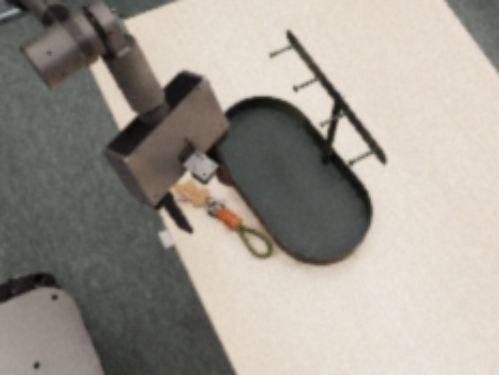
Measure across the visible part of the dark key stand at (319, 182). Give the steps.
Actual size ≈ 28.6 cm
Edge pixels: (253, 96), (363, 239)
Size in the image = √((363 - 253)² + (239 - 96)²) = 180 px
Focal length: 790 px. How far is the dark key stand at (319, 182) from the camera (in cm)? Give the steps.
Depth = focal length × actual size / size in the image = 790 × 28.6 / 180 = 125.5 cm
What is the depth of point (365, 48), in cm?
131.4
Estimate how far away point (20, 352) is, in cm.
153.5
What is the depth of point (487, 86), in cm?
128.5
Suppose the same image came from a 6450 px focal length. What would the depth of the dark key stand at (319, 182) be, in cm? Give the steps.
Depth = focal length × actual size / size in the image = 6450 × 28.6 / 180 = 1024.8 cm
